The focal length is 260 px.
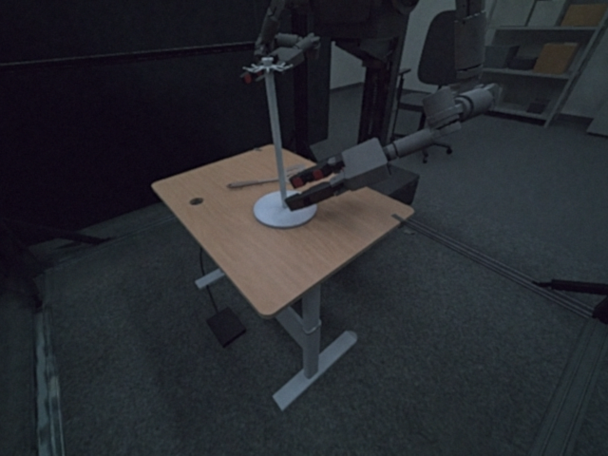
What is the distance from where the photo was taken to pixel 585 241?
1.634 m

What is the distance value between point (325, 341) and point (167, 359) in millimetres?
672

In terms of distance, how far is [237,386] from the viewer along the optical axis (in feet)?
3.341

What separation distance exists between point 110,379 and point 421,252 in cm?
163.0

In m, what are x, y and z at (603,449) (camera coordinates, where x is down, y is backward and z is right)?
(0.710, -0.869, 0.957)

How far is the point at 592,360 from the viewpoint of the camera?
106.8 centimetres

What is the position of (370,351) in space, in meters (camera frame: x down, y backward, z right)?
(0.522, -1.120, 0.279)

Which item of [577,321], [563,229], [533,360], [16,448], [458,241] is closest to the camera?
[16,448]

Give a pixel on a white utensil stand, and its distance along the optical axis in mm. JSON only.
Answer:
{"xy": [272, 204], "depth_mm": 883}

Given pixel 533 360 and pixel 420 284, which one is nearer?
pixel 533 360

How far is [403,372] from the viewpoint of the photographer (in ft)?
3.457

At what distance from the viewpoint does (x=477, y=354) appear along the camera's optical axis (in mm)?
1108

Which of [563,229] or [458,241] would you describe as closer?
[458,241]

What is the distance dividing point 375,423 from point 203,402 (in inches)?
24.62

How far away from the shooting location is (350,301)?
131.6 cm

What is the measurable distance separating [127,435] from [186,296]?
0.578 m

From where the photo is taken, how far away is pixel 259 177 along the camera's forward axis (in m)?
1.061

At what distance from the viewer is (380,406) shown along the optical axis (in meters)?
0.965
